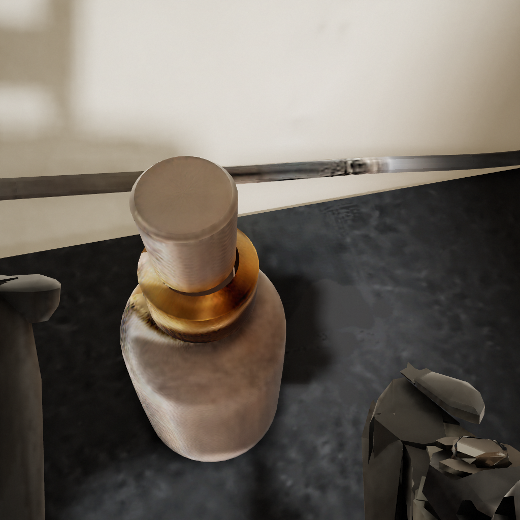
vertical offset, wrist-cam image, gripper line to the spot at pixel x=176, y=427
down by 0.8 cm
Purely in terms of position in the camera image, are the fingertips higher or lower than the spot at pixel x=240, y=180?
lower
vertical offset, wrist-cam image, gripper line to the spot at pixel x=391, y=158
up by 5.5 cm
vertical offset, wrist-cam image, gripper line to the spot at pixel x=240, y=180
up by 4.7 cm
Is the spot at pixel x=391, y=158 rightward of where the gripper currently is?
yes
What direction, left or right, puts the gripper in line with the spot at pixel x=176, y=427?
left
